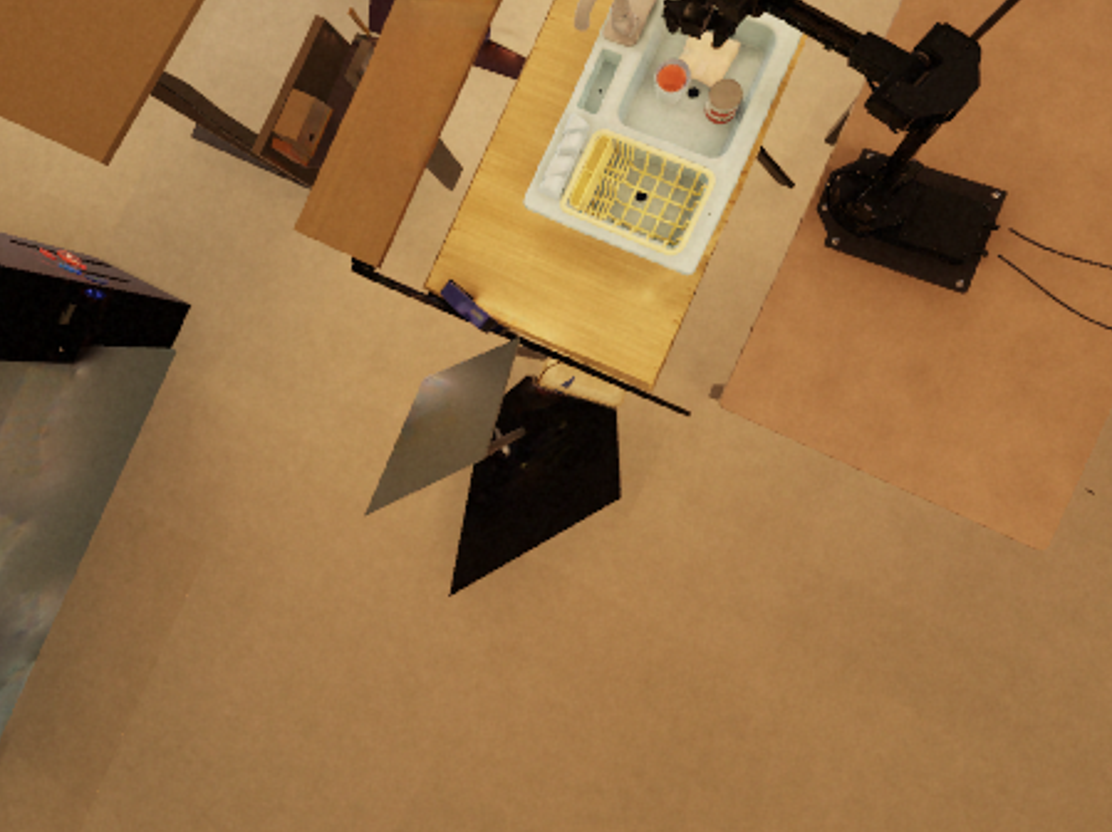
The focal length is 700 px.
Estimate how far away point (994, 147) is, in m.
1.016
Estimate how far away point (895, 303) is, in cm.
102.3
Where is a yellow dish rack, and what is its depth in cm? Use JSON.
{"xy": [595, 162], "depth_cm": 103.6}
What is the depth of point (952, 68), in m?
0.685
